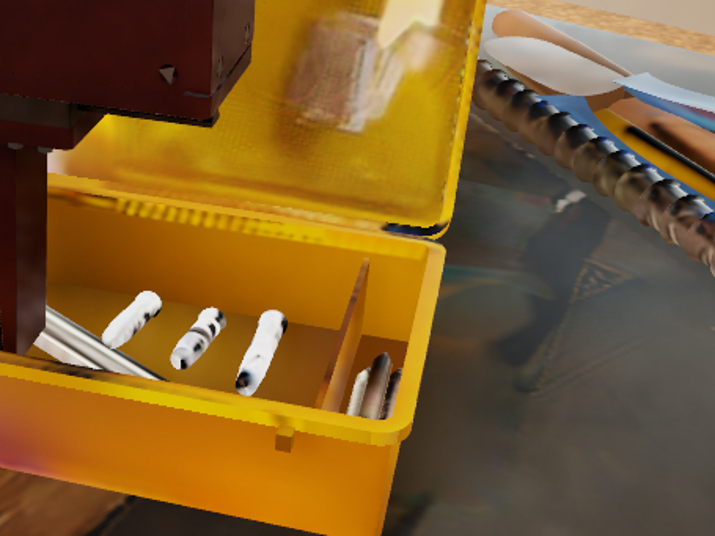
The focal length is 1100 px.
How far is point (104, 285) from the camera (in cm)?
39.2
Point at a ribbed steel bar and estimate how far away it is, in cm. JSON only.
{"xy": [560, 134], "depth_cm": 50.0}
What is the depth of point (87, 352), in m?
0.352
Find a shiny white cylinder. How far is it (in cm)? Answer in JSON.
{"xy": [274, 323], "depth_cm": 36.4}
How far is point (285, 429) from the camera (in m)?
0.273
